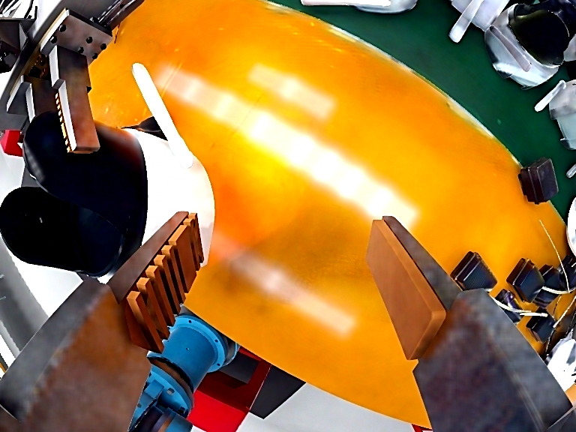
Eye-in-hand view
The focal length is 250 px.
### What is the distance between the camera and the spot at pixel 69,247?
13.6 cm

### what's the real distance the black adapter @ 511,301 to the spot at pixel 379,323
19.2 cm

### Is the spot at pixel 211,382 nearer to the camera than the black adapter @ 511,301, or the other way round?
the black adapter @ 511,301

